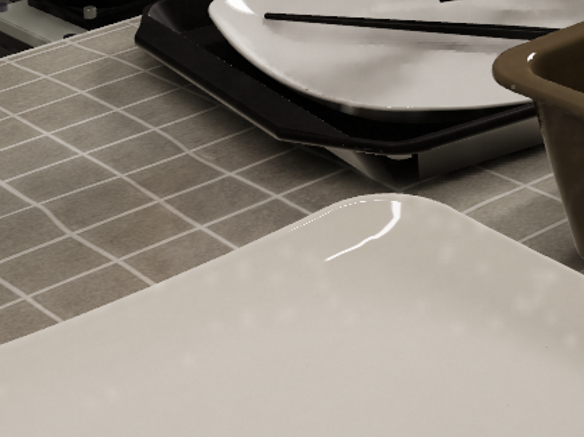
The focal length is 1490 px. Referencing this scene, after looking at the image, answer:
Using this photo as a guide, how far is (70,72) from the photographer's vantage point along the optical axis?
0.918m

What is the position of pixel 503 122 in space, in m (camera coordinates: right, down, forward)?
(0.106, -0.048, 0.748)

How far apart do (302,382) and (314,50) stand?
44.3 centimetres

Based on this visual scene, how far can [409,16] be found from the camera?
0.935 meters

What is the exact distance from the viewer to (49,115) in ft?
2.815

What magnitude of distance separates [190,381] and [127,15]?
0.572m

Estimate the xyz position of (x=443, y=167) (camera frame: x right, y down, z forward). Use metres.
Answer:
(0.076, -0.025, 0.754)

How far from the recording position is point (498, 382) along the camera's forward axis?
0.472 metres

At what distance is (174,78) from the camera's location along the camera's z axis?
898 millimetres

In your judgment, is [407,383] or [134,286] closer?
[407,383]

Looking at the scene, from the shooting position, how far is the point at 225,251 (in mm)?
699

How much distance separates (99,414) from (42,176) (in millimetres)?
338

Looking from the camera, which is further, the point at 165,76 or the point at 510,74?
the point at 165,76

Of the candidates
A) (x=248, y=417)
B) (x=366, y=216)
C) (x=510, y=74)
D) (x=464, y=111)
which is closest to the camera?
(x=248, y=417)

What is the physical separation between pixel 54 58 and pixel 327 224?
1.459 ft

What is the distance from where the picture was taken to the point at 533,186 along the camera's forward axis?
74.2cm

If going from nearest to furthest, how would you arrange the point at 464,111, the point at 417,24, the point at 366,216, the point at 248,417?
the point at 248,417 → the point at 366,216 → the point at 464,111 → the point at 417,24

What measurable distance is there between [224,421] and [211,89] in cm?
37.7

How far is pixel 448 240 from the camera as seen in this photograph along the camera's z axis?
53.3 cm

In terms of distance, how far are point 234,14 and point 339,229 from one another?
40.2 centimetres

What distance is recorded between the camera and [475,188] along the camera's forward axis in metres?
0.745

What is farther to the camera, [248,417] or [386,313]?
[386,313]

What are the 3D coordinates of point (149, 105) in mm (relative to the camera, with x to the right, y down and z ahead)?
(-83, -65, 862)
